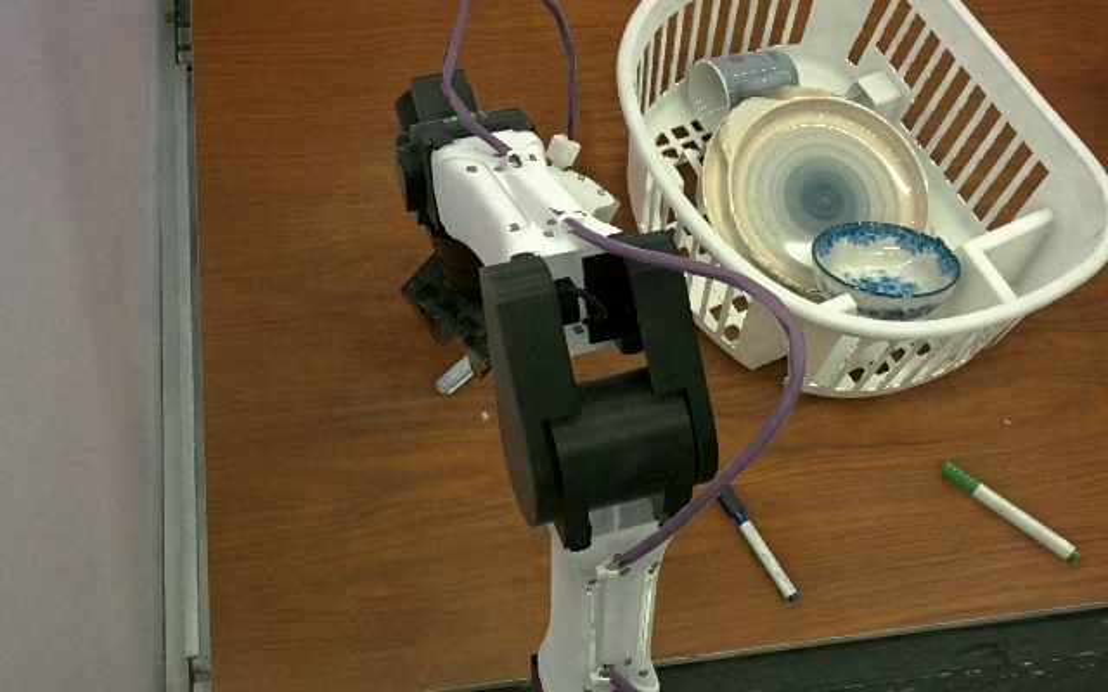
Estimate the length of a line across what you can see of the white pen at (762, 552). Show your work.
Actual size ~ 6.9 cm
Opposite edges: (744, 524), (795, 600)
Size in pixels = sqrt((795 - 744)**2 + (600 - 524)**2) = 92 px
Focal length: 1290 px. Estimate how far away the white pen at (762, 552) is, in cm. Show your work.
Distance = focal length * actual size / size in pixels = 1290 * 6.9 / 92 = 96.8 cm
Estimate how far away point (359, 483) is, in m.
1.014
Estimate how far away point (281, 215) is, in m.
1.132
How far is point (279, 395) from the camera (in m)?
1.046
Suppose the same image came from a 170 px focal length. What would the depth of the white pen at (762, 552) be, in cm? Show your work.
Distance = focal length * actual size / size in pixels = 170 * 6.9 / 92 = 12.8 cm
